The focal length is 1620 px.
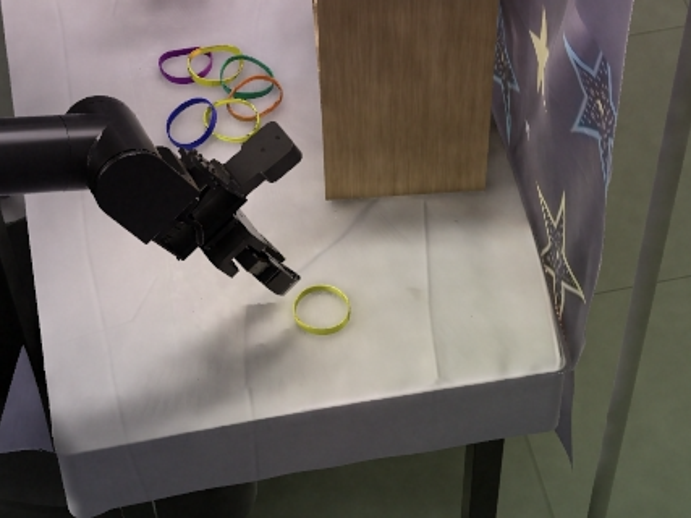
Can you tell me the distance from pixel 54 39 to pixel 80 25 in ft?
0.140

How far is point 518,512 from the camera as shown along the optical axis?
8.509 ft

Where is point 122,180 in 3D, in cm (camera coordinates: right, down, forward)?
(-21.3, -7.5, 155.1)

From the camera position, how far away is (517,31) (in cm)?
189.0

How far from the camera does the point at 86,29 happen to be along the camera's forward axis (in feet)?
7.319

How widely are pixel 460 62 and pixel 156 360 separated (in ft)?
1.616

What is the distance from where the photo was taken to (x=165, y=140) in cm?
210.4

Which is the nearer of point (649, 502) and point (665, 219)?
point (665, 219)

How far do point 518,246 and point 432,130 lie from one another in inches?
7.09

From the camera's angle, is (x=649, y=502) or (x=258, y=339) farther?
(x=649, y=502)

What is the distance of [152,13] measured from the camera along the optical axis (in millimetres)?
2248

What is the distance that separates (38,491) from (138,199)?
88.1 cm

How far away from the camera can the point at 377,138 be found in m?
1.950

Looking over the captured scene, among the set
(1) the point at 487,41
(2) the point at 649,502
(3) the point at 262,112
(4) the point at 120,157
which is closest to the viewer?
(4) the point at 120,157

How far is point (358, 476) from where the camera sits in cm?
264.0

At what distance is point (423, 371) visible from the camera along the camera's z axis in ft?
6.153

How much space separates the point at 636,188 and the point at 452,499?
2.442 feet

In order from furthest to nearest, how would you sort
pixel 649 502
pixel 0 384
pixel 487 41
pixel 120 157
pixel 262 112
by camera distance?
pixel 649 502, pixel 0 384, pixel 262 112, pixel 487 41, pixel 120 157

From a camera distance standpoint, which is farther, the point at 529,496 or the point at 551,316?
the point at 529,496

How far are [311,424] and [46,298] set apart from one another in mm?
360

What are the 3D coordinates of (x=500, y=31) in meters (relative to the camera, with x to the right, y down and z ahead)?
(0.193, -0.282, 2.015)

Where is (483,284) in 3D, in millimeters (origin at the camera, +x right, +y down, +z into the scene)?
(165, 30, 1951)

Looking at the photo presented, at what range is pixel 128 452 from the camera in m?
1.838
